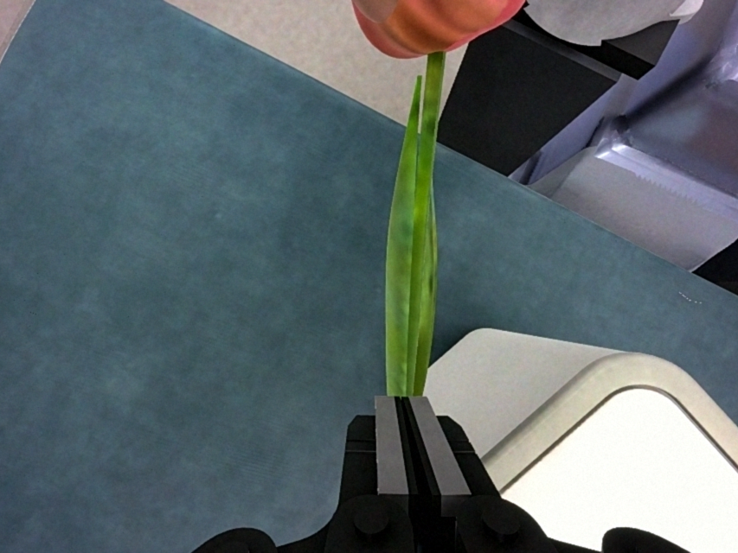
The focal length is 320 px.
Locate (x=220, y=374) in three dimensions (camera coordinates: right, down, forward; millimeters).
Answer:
(-132, 87, 282)

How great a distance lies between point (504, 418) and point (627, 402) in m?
0.044

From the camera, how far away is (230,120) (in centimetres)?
29.5

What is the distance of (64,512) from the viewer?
0.276 meters

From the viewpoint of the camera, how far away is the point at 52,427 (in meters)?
0.281

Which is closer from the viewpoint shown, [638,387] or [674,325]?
[638,387]

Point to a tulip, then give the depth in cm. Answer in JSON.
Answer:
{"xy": [416, 305], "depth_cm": 8.3}

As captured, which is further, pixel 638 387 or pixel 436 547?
pixel 638 387

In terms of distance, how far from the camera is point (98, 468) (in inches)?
10.96

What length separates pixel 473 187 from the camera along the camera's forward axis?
0.952ft

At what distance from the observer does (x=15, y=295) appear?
287 millimetres

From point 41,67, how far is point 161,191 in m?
0.170

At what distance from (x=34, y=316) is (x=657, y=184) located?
0.715 meters

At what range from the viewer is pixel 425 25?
0.052 metres

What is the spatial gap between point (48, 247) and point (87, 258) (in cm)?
3.9

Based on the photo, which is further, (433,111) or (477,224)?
(477,224)

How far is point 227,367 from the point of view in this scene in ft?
0.927

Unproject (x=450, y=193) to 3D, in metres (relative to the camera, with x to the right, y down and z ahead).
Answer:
(0.072, -0.075, 0.290)
